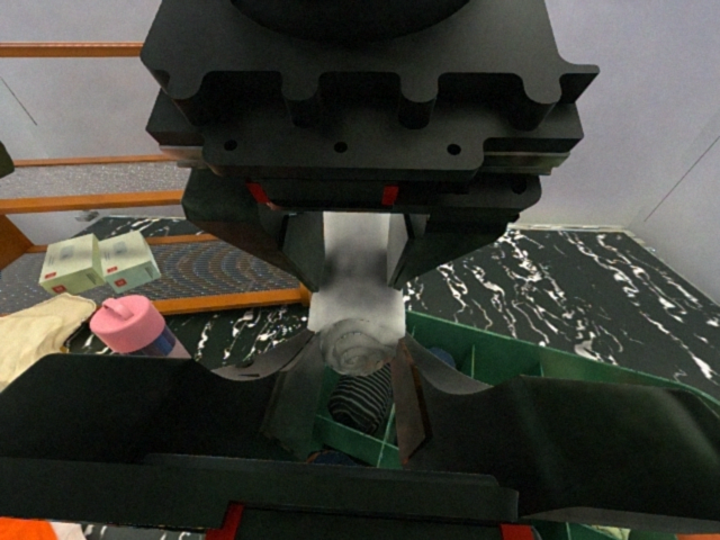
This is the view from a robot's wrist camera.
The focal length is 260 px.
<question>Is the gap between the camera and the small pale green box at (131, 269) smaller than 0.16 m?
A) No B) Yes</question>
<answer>A</answer>
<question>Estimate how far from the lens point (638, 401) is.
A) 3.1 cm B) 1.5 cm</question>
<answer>A</answer>
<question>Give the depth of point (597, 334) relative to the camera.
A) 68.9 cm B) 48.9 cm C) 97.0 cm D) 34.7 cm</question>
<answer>D</answer>
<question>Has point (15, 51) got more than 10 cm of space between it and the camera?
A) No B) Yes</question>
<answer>B</answer>
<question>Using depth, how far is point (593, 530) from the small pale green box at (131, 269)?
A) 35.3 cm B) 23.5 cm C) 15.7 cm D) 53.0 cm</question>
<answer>D</answer>
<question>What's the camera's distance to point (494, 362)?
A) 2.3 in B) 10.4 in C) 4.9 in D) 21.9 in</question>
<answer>B</answer>
